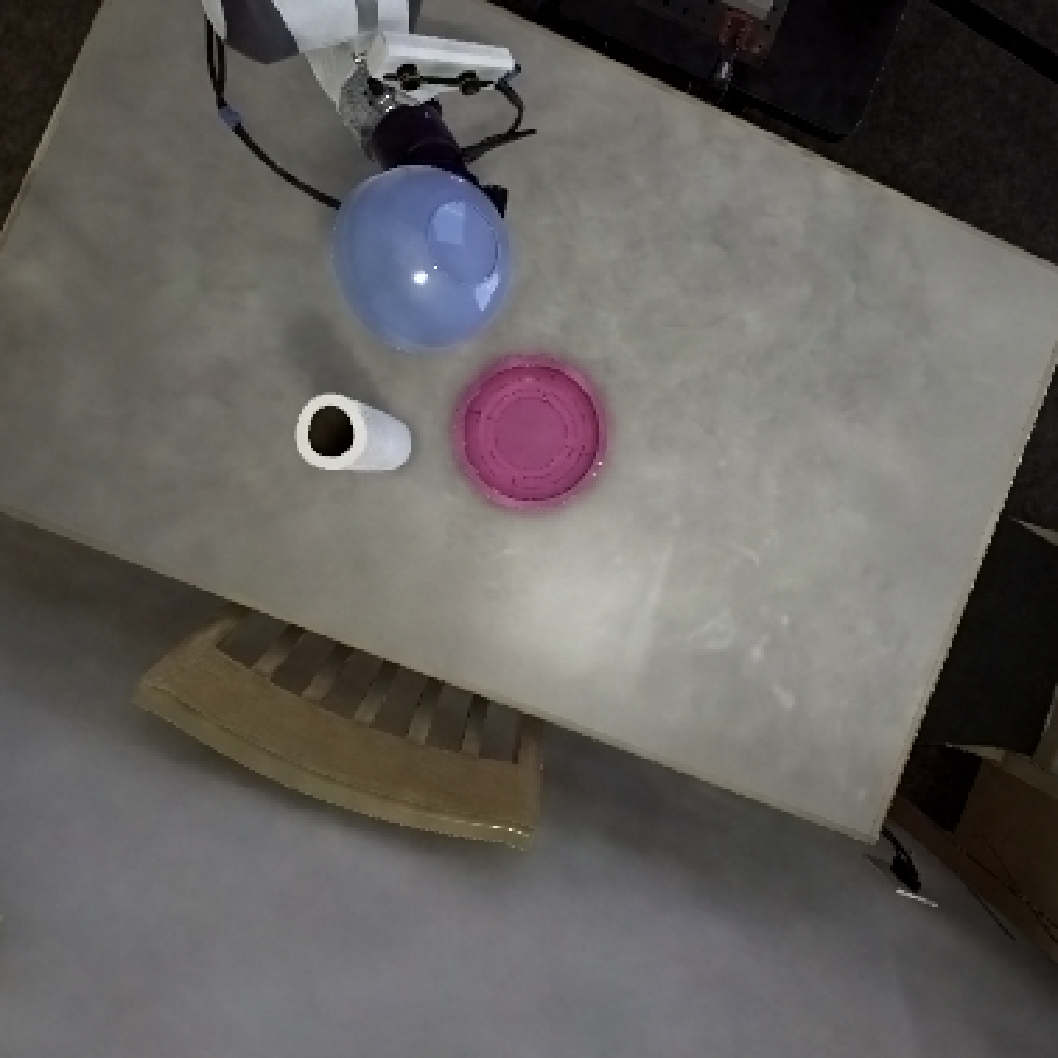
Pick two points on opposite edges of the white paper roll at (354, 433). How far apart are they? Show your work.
Physical size ≈ 5.5 cm
Edges: (354, 400), (354, 470)
Size in pixels = 470 - 400 = 70 px
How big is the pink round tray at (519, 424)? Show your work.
Physical size ≈ 17.8 cm
Edges: (530, 355), (530, 509)
Size in pixels = 509 - 355 = 154 px
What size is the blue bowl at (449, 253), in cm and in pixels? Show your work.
Physical size ≈ 14.0 cm
Edges: (393, 168), (452, 346)
Size in pixels = √((452 - 393)² + (346 - 168)²) = 188 px
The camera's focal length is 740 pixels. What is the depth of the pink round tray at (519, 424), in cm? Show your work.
Depth = focal length × physical size / size in pixels = 740 × 17.8 / 154 = 85.5 cm
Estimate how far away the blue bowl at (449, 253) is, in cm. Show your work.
Depth = focal length × physical size / size in pixels = 740 × 14.0 / 188 = 55.1 cm
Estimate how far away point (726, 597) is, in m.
0.89
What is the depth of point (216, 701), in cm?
73.1
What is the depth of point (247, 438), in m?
0.84
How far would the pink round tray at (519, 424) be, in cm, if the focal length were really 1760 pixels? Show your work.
Depth = focal length × physical size / size in pixels = 1760 × 17.8 / 154 = 203.4 cm
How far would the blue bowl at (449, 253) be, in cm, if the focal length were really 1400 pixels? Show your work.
Depth = focal length × physical size / size in pixels = 1400 × 14.0 / 188 = 104.3 cm
